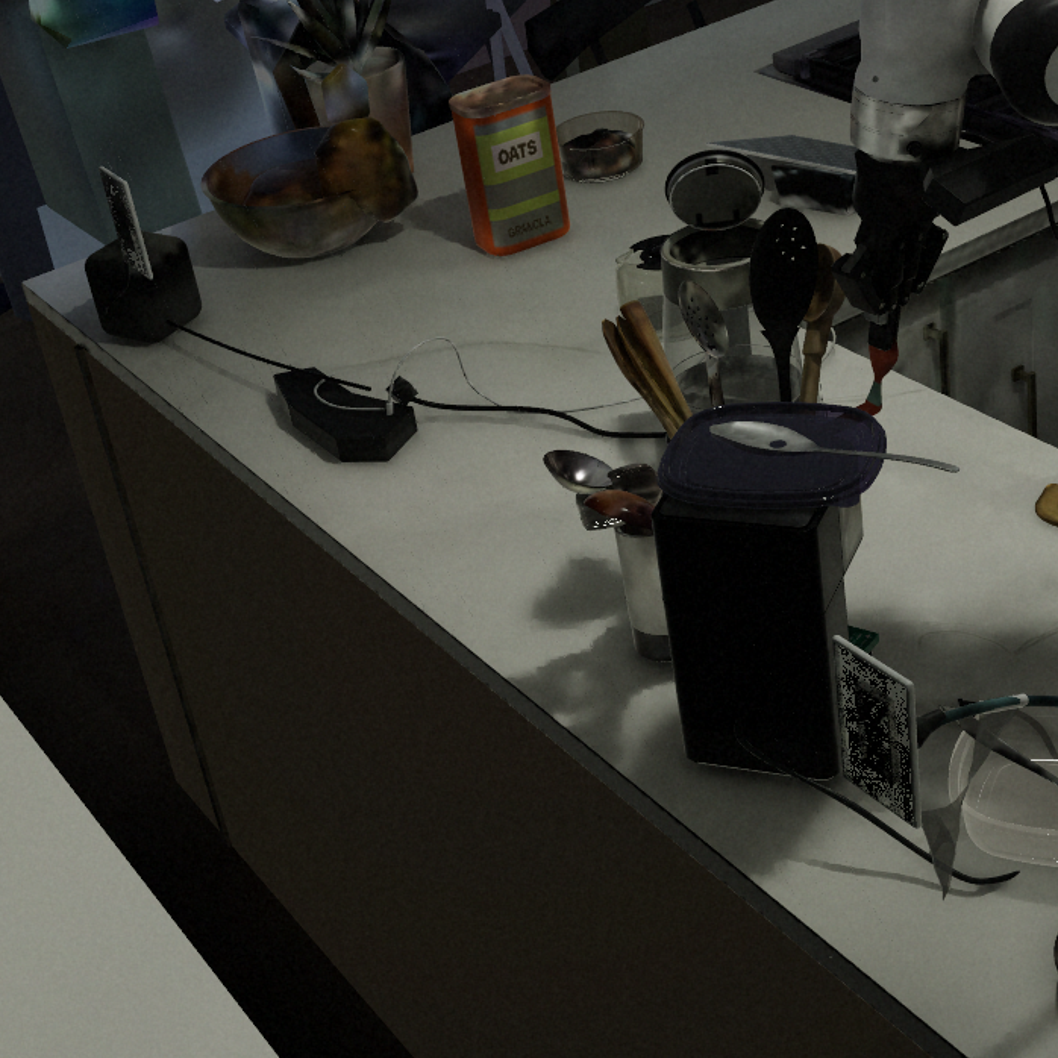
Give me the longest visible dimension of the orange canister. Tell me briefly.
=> 0.22m.
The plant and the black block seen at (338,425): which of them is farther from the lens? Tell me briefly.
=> The plant is deeper.
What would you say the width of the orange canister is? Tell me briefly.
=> Close to 0.13m.
